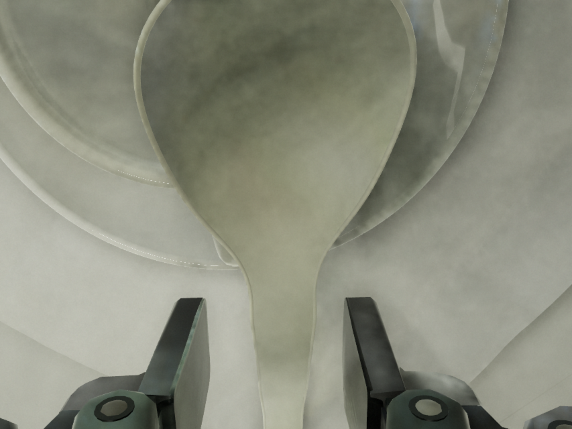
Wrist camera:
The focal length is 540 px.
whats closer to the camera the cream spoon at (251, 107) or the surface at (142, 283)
the cream spoon at (251, 107)

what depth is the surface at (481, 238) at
roughly 5.7 inches

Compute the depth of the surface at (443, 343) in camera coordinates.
roughly 6.0 inches

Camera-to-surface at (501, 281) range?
roughly 5.7 inches

